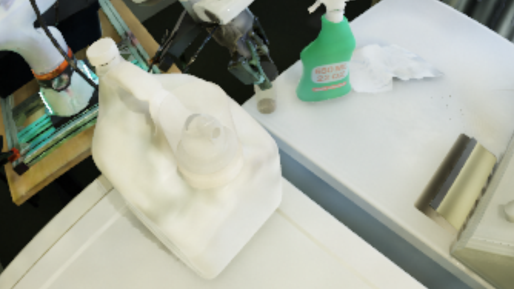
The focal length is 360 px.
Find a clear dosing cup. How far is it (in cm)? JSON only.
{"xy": [193, 136], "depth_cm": 26.5}
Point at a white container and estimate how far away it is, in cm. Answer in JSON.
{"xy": [153, 182], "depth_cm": 32.2}
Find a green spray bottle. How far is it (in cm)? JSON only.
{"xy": [333, 42], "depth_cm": 62.3}
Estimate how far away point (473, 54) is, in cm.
86.3
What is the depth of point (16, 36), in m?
0.548
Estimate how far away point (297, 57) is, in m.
2.133
